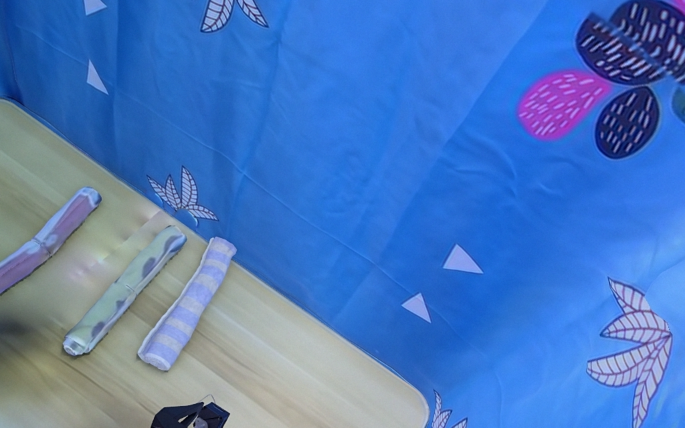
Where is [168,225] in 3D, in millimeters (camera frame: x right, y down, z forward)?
(-311, 21, 977)

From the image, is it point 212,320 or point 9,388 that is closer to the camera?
point 9,388

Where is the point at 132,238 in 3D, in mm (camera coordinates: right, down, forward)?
(-376, 44, 976)

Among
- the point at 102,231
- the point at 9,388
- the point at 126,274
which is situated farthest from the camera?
the point at 102,231

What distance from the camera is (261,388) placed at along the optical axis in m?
0.90

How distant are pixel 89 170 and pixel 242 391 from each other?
504mm

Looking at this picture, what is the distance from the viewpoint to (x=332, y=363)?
0.96 m

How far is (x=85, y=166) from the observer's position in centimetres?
102.6

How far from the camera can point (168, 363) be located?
85.3 centimetres

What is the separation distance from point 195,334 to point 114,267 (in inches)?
7.21

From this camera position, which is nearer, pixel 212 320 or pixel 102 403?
pixel 102 403

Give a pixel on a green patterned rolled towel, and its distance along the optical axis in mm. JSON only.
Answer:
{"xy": [149, 263], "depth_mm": 923}

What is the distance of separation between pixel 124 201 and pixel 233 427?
454 millimetres

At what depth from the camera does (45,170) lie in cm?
99.7

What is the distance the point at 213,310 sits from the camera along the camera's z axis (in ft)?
3.11

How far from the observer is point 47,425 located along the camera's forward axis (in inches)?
30.89

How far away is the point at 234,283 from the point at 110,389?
0.863 feet

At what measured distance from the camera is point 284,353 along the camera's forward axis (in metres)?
0.94

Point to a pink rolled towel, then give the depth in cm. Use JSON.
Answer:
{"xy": [87, 204], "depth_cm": 95.3}
